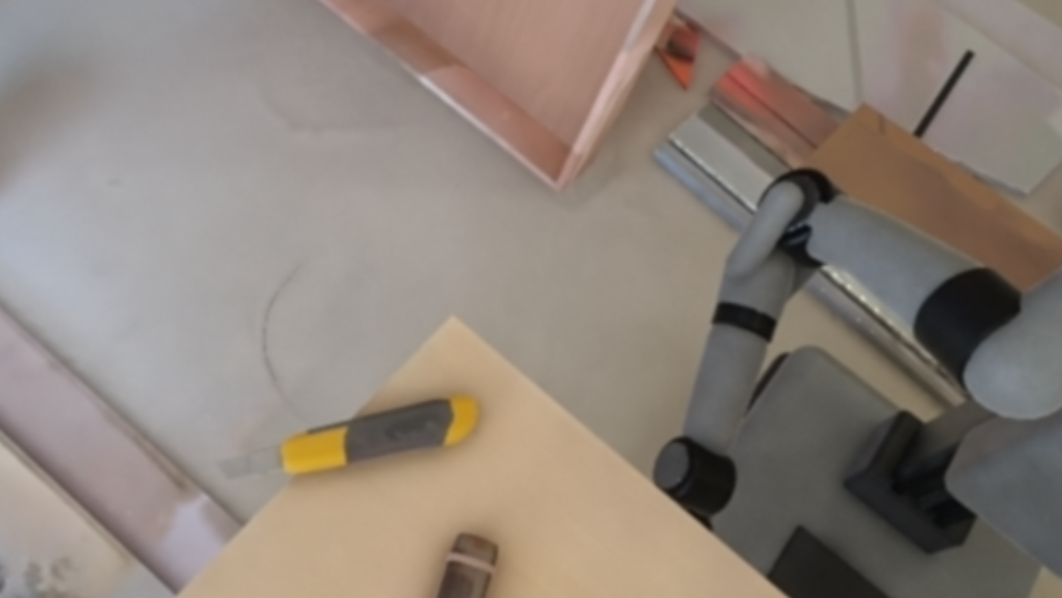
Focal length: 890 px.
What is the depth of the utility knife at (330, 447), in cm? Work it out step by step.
True size ≈ 17.5 cm
Edge pixels: (222, 473), (477, 413)
Size in pixels = √((477 - 222)² + (473 - 413)²) = 262 px
Depth = focal length × true size / size in pixels = 890 × 17.5 / 262 = 59.4 cm
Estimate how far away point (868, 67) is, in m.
2.008
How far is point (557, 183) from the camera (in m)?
1.698
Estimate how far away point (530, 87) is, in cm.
175.4
